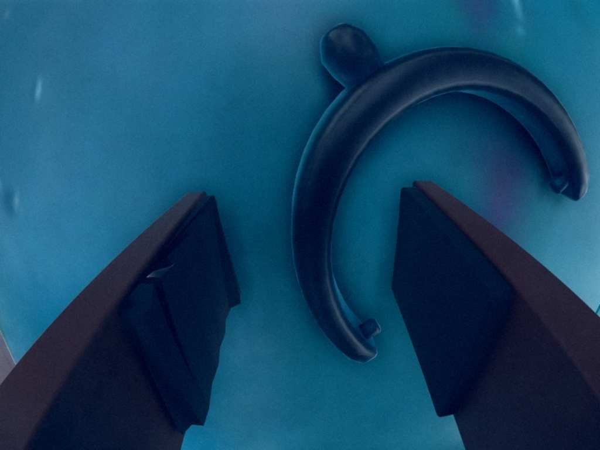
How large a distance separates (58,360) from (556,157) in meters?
0.11

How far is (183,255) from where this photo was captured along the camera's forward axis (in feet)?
0.14

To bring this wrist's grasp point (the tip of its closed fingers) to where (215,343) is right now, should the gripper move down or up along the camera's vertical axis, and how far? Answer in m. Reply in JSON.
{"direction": "down", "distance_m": 0.017}

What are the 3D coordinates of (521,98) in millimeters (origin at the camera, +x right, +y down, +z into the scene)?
(49, -28, 51)

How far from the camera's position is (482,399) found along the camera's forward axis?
1.19 inches

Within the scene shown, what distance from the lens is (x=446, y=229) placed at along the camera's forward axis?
0.133ft

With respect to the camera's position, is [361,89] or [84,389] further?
[361,89]

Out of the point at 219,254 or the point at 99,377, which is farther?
the point at 219,254

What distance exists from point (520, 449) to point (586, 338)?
1.4 centimetres

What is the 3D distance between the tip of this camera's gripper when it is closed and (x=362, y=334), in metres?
0.03

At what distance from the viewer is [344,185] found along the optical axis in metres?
0.06

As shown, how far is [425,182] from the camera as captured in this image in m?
0.06

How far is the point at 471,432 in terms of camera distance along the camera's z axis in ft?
0.10

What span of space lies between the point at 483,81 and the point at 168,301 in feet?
0.22

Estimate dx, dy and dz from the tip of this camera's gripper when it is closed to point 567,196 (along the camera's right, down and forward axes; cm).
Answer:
(7.9, -1.3, 0.3)

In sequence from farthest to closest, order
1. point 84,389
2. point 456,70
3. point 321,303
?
point 321,303 > point 456,70 > point 84,389

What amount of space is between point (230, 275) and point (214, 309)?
1.2 cm

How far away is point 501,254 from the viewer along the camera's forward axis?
0.105ft

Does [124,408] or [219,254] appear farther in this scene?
[219,254]

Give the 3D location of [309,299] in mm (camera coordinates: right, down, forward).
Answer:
(2, 17, 68)

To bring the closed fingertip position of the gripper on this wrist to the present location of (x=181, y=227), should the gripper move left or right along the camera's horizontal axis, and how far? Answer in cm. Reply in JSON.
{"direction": "left", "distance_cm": 2.2}

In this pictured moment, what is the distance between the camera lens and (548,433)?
0.02 m

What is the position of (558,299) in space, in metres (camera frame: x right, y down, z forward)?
(0.027, 0.008, 0.023)

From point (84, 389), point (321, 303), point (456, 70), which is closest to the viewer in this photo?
point (84, 389)

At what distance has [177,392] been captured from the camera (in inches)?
1.36

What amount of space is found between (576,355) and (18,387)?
0.158 feet
